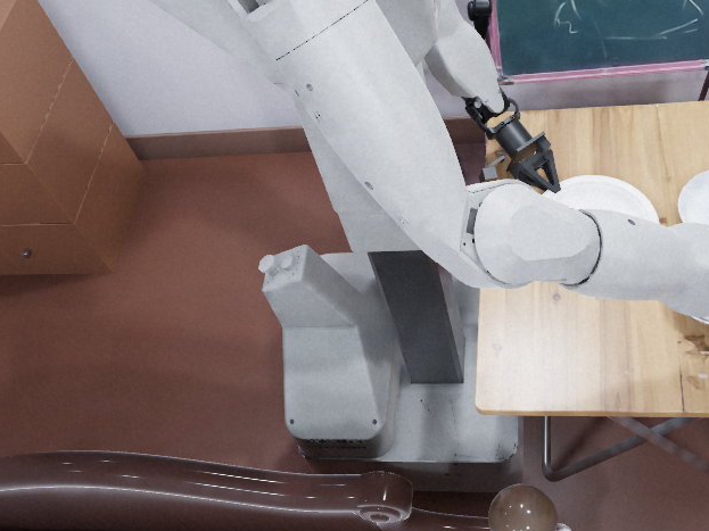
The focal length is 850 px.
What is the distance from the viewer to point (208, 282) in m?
2.553

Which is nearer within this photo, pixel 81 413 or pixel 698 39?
pixel 698 39

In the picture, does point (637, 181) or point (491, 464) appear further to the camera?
point (491, 464)

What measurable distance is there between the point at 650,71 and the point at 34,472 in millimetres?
1523

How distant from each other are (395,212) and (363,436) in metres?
1.007

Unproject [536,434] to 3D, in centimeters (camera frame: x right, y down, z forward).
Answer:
(44.9, 41.8, 206.3)

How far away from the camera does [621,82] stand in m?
2.380

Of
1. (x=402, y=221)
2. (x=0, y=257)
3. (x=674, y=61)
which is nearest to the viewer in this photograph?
(x=402, y=221)

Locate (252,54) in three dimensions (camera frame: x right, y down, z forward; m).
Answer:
(-0.133, -0.277, 1.121)

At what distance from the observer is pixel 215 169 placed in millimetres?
2816

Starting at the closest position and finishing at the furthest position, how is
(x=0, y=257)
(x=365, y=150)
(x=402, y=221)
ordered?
(x=365, y=150) < (x=402, y=221) < (x=0, y=257)

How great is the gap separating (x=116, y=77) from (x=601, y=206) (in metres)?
1.646

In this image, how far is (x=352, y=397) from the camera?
5.867 feet

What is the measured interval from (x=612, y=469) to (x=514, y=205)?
4.291 feet

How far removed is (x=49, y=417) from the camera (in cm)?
240.0

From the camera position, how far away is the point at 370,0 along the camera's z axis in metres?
0.804

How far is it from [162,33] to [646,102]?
4.617 feet

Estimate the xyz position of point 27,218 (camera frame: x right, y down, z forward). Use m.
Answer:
(-0.921, -0.132, 2.457)

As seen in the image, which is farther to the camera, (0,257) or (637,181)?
(0,257)

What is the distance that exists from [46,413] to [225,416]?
1.744ft

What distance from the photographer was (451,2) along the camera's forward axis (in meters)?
1.505

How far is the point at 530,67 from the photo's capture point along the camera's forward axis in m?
1.980

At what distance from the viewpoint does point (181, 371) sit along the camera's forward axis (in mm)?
2394
